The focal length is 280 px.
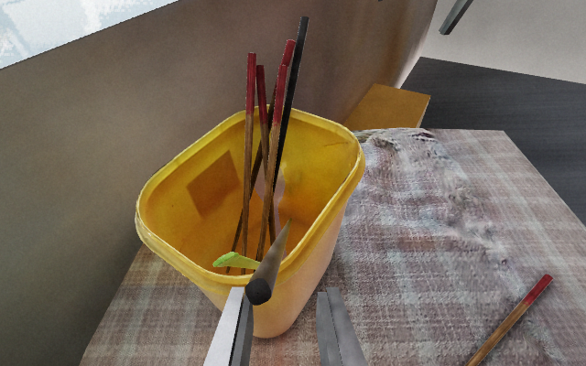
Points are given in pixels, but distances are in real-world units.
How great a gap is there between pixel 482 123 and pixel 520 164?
1550mm

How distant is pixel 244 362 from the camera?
0.242 feet

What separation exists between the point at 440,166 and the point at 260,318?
0.998 ft

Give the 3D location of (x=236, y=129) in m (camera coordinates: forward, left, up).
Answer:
(0.237, 0.049, 0.046)

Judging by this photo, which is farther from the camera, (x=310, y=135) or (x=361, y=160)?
(x=310, y=135)

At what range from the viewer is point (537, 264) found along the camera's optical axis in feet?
0.942

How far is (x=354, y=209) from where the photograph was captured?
0.318 metres

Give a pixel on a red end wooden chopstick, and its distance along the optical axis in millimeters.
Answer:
[249, 96], 217 millimeters

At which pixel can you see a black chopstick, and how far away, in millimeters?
(259, 288), 74 millimeters

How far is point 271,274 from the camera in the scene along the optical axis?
0.275 feet

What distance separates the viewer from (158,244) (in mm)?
156

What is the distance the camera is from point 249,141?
225mm

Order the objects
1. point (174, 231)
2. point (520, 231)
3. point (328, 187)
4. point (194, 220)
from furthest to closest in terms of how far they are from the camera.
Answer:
point (520, 231) > point (328, 187) > point (194, 220) > point (174, 231)

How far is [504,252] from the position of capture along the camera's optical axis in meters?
0.297

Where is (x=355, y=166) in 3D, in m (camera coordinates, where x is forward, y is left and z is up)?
(0.183, -0.040, 0.011)

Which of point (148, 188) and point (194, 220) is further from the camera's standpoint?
point (194, 220)

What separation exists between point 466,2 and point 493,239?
0.238m

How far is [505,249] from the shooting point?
29.9cm

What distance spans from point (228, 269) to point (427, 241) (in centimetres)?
21.0
